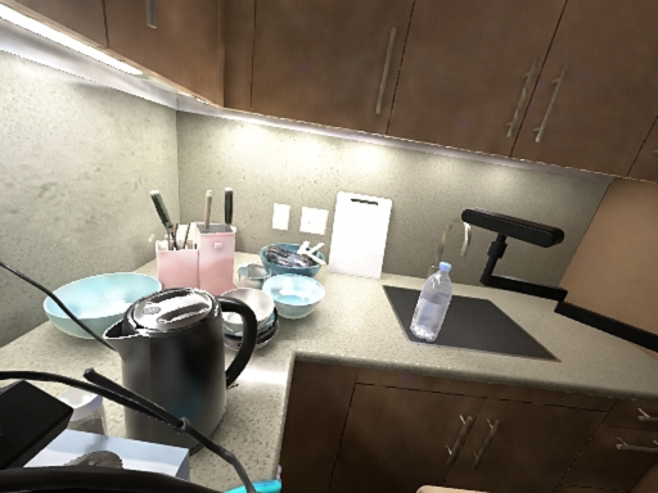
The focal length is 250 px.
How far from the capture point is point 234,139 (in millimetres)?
1059

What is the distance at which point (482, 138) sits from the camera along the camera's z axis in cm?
79.3

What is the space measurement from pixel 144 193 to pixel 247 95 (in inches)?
20.41

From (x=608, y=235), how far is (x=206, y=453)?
5.432 ft

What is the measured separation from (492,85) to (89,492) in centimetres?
103.5

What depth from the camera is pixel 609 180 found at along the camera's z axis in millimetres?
1133

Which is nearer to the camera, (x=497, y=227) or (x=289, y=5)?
(x=497, y=227)

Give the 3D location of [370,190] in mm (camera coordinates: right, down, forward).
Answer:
(188, -252, 1137)

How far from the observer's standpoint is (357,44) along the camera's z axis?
708mm

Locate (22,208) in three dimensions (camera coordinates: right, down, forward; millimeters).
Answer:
(-655, -81, 539)

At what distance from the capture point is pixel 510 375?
2.334 feet

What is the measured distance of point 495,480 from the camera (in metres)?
0.896

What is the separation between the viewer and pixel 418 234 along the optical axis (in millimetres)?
1207

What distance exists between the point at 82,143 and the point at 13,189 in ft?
0.659

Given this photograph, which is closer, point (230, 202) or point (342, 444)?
point (230, 202)

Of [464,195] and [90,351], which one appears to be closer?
[90,351]

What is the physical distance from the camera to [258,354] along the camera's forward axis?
2.076 ft
